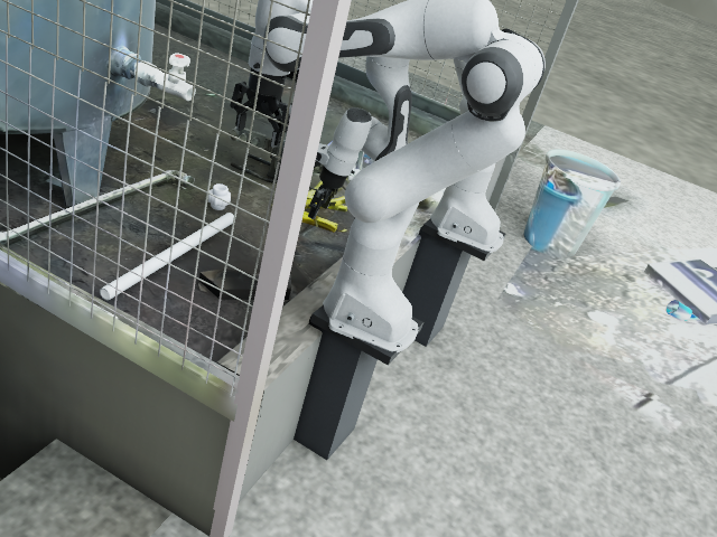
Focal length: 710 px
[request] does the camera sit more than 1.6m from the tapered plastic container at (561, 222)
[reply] Yep
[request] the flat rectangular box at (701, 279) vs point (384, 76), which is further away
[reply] flat rectangular box at (701, 279)
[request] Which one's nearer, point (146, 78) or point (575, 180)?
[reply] point (146, 78)
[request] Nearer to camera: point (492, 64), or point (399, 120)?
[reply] point (492, 64)
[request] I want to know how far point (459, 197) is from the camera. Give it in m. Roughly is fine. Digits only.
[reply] 2.0
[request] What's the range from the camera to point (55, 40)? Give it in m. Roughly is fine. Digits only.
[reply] 1.6
